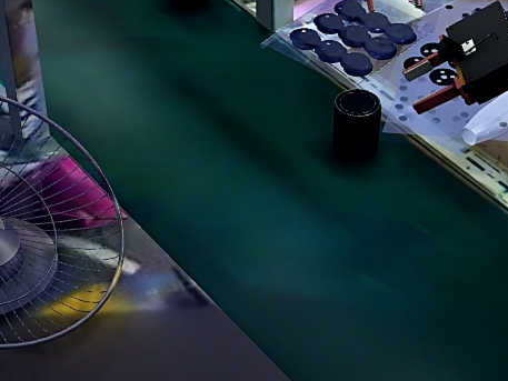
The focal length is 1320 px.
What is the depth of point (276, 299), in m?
1.72
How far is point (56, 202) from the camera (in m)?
1.83
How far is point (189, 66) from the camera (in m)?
2.13
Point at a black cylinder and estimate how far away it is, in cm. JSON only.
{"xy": [357, 119], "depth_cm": 189.4}
